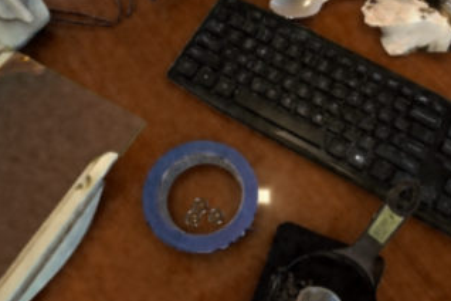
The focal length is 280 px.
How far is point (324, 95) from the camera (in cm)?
30.5
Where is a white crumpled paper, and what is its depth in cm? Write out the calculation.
Pixel: (417, 31)
Endpoints: (364, 3), (446, 50)
Size in pixels = √((446 − 364)² + (50 − 3)²) = 95 px
Physical size ≈ 11.6 cm
Distance from the camera = focal length × physical size / size in pixels = 280 × 11.6 / 95 = 34.2 cm
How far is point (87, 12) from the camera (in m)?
0.340
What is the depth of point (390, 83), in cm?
30.9
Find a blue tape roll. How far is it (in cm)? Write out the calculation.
Pixel: (204, 242)
Endpoints: (142, 196), (258, 196)
Size in pixels = 258 − 142 = 116 px
Physical size ≈ 10.7 cm
Distance from the camera = focal length × physical size / size in pixels = 280 × 10.7 / 116 = 25.8 cm
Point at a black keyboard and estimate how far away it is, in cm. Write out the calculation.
Pixel: (270, 60)
Endpoints: (350, 183), (403, 76)
Size in pixels = √((403 − 350)² + (183 − 76)²) = 119 px
Physical size ≈ 13.8 cm
Distance from the camera = focal length × physical size / size in pixels = 280 × 13.8 / 119 = 32.5 cm
